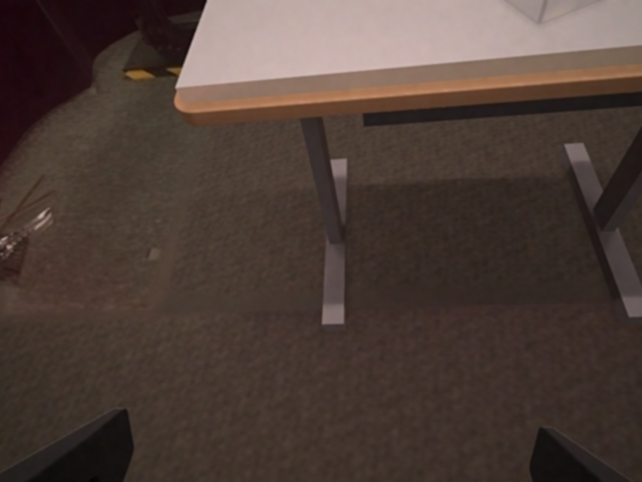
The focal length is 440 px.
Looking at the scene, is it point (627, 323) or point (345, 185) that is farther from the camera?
point (345, 185)

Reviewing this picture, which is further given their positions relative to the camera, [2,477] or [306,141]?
[306,141]

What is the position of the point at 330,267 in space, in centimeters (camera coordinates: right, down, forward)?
(2.3, 6.6, 108.5)

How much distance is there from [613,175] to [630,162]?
71 mm

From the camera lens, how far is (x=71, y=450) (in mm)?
86

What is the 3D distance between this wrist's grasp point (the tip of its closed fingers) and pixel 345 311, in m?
0.941

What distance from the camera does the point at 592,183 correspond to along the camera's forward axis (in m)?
1.107

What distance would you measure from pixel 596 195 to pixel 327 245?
69.7 centimetres

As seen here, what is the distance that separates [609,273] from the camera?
38.54 inches

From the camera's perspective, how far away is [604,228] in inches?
39.91

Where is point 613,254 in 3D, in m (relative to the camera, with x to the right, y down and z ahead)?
(0.679, 0.032, 0.988)

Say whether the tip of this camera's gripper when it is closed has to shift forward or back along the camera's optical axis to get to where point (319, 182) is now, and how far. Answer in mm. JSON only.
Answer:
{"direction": "forward", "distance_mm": 821}

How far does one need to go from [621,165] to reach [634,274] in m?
0.247

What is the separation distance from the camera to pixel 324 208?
1.004m

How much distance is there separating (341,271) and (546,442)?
975 millimetres

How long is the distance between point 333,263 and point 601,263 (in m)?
0.640

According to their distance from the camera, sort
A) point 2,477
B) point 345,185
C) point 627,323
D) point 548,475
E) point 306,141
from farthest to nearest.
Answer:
point 345,185, point 627,323, point 306,141, point 548,475, point 2,477

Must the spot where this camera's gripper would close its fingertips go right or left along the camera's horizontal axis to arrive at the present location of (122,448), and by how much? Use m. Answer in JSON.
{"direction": "left", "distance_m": 0.050}

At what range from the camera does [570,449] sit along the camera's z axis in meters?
0.091

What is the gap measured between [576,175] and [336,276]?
68.9cm

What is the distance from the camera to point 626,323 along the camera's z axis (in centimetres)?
93.2

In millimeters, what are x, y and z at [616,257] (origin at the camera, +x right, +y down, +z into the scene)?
(684, 37, 984)

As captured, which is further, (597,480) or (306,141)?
(306,141)

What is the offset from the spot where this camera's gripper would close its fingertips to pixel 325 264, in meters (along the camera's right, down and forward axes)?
(0.009, 0.011, 0.984)

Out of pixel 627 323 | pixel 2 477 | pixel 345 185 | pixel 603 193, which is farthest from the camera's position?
pixel 345 185

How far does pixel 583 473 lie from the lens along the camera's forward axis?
0.276ft

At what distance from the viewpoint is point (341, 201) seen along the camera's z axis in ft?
3.930
